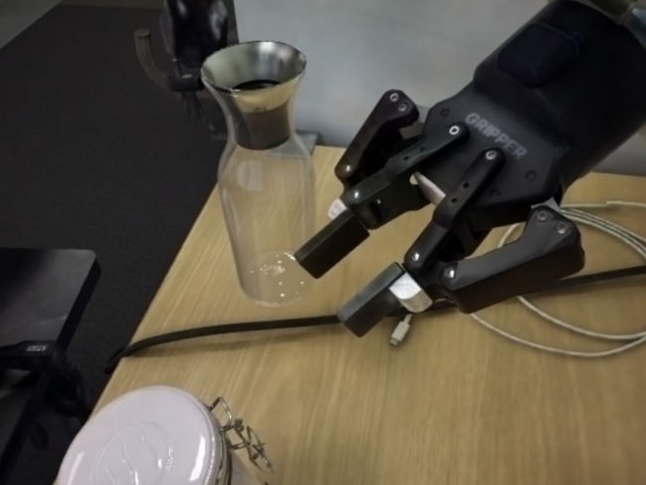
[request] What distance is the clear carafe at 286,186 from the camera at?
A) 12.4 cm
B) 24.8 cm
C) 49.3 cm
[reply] C
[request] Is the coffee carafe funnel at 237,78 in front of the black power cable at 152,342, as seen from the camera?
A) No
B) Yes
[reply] B
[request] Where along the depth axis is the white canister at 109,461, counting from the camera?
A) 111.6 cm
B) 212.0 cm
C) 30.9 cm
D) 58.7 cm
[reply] C
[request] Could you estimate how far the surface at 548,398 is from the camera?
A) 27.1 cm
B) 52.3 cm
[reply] B
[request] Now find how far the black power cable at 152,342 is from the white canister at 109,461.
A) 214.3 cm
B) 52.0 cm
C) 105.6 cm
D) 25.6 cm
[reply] D
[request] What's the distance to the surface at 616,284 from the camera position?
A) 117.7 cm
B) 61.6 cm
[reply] B
